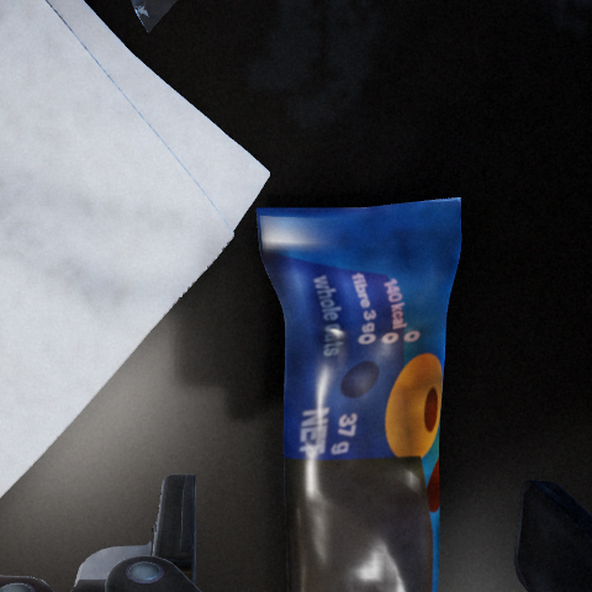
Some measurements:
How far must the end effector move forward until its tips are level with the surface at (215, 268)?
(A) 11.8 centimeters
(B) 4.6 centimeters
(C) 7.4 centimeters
(B)

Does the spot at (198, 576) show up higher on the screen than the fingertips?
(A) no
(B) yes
(A)

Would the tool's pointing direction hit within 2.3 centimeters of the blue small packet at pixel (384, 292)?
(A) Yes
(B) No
(B)

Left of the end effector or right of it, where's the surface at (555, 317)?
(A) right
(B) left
(A)

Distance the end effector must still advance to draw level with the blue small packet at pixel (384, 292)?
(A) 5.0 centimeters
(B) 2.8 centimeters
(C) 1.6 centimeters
(B)

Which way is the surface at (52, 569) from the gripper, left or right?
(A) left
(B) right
(A)

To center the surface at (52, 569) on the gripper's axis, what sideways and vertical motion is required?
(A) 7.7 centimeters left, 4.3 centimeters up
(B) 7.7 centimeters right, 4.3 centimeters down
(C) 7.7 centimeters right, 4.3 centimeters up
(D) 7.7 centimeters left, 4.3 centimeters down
(D)

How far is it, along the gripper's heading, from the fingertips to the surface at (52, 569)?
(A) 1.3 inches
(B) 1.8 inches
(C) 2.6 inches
(B)

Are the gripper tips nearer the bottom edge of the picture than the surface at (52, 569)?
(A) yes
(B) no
(B)

